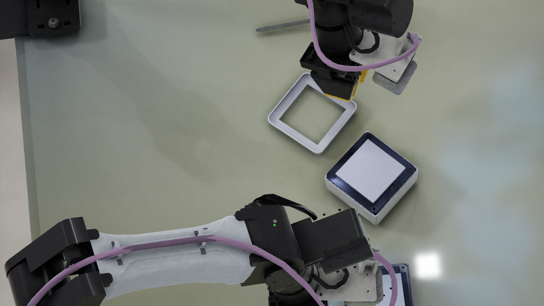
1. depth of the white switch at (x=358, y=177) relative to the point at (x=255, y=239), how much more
38 centimeters.
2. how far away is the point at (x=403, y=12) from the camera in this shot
I'd say 238 centimeters.
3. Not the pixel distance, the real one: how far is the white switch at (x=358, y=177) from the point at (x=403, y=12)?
About 25 centimeters.
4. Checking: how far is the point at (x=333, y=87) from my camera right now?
Somewhere near 250 centimeters.
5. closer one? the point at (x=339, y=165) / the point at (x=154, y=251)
The point at (x=154, y=251) is nearer.
